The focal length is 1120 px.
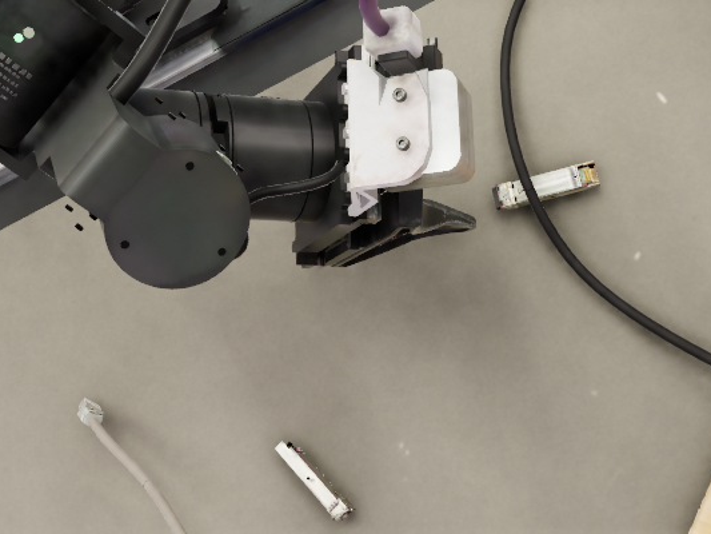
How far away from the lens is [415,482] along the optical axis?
639mm

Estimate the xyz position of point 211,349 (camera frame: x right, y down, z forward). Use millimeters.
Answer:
(-89, 51, 690)

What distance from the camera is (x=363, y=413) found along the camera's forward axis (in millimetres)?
655

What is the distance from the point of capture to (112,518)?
27.18 inches

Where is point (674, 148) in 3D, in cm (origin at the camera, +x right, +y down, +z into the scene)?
(17.7, -6.6, 62.8)

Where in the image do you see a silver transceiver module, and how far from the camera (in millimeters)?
(584, 175), 634 millimeters

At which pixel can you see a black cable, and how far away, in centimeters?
[506, 107], 64.5 centimeters

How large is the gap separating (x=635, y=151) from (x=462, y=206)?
10.2cm

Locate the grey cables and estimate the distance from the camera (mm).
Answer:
(163, 506), 578 mm

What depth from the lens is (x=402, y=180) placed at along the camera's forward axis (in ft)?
1.430

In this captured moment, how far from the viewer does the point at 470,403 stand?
638mm

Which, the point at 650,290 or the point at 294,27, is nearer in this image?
the point at 650,290

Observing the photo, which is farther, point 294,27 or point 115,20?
point 294,27

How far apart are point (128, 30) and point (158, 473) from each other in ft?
1.036

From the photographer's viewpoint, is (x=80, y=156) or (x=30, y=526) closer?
(x=80, y=156)

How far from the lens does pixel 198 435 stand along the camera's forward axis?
683 mm

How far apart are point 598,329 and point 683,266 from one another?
0.057 meters

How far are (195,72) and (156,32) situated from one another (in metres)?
0.302

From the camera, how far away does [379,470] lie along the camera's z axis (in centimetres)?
64.7

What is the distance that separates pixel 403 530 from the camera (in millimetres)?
637
